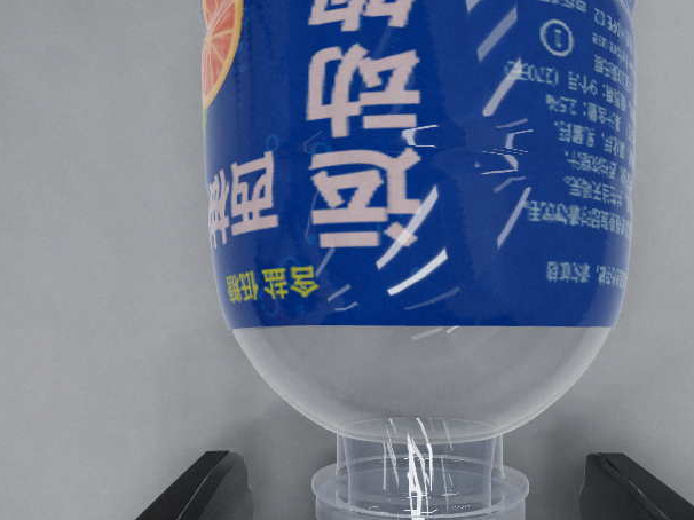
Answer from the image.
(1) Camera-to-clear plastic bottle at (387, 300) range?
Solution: Roughly 0.061 m
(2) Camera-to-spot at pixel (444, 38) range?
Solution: Roughly 0.061 m
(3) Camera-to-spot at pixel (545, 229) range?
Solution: Roughly 0.062 m
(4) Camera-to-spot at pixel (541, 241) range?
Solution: Roughly 0.062 m
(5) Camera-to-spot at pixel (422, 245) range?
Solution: Roughly 0.060 m
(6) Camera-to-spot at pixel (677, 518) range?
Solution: Roughly 0.071 m
